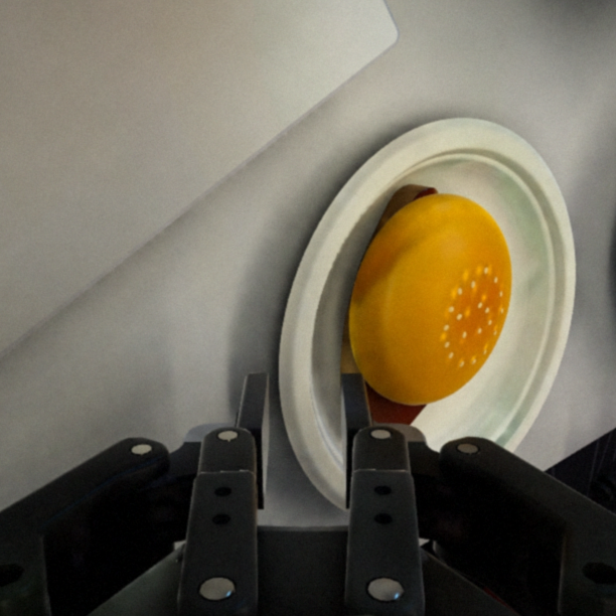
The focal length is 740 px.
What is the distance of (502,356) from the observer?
31.9 centimetres

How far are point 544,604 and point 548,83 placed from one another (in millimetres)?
220

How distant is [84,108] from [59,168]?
0.013 m

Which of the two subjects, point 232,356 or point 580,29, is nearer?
point 232,356

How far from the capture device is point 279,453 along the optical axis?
259 millimetres

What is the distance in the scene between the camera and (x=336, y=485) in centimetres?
25.5

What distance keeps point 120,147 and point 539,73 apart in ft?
0.665

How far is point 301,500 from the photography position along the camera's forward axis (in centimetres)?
27.1

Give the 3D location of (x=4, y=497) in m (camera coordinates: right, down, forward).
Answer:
(-0.082, 0.052, 0.202)

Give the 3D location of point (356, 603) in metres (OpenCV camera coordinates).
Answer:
(0.007, 0.043, 0.110)

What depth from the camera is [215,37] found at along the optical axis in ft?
0.517

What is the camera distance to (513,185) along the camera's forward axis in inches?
11.23

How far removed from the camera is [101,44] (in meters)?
0.145

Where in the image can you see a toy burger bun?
(459, 306)

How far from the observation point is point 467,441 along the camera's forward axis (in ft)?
0.539

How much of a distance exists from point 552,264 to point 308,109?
0.170m

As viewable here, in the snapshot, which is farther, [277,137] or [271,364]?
[271,364]

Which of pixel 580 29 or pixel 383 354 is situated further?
pixel 580 29
